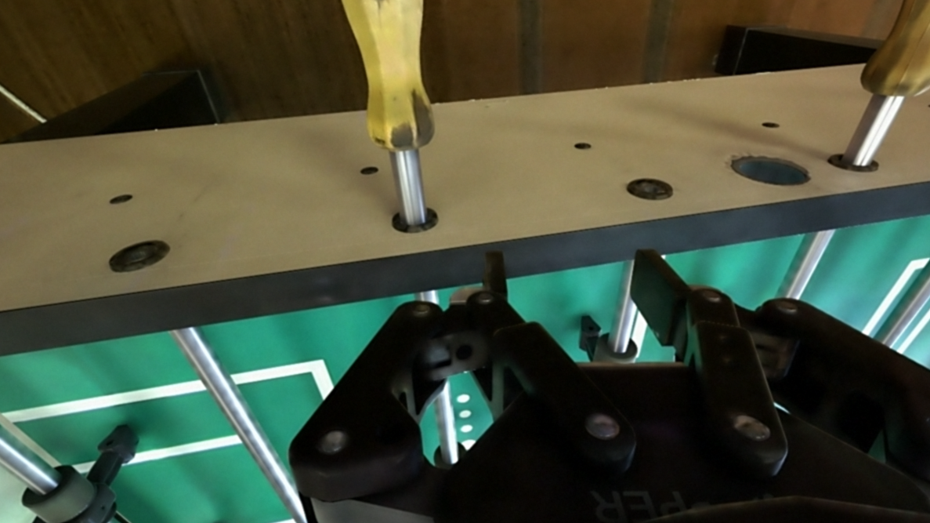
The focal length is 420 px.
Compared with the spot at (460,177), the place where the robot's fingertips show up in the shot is lower.
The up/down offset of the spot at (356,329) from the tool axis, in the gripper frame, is 14.2 centimetres down.
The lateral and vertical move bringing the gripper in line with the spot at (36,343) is 25.4 centimetres left and 4.8 centimetres down.
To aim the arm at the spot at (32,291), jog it 25.6 centimetres left and 2.5 centimetres down.
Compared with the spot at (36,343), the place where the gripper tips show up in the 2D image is higher.
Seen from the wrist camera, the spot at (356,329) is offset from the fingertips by 14.9 centimetres left.
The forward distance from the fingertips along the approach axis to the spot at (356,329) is 16.4 centimetres.
